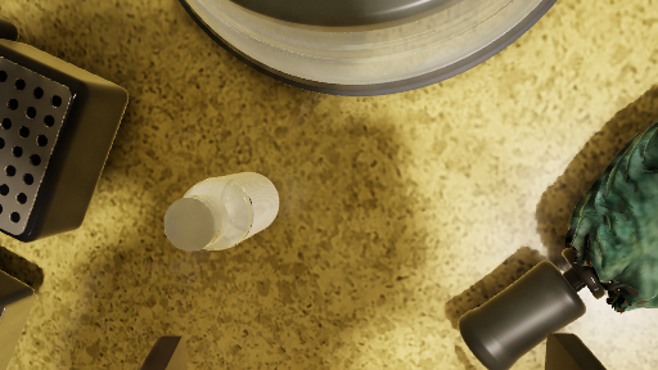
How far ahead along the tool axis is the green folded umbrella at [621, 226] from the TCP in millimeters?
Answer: about 119 mm
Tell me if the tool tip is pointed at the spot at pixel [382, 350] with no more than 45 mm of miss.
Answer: no
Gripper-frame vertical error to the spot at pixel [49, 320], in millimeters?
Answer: down: 90 mm
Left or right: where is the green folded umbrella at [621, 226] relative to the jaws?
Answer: right
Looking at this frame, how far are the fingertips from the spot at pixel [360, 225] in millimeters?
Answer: about 190 mm
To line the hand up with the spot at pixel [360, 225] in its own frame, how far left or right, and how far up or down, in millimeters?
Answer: right: 9 mm, down: 20 mm
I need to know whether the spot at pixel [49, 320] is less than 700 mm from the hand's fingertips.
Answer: yes
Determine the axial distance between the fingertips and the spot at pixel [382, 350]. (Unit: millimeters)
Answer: about 177 mm
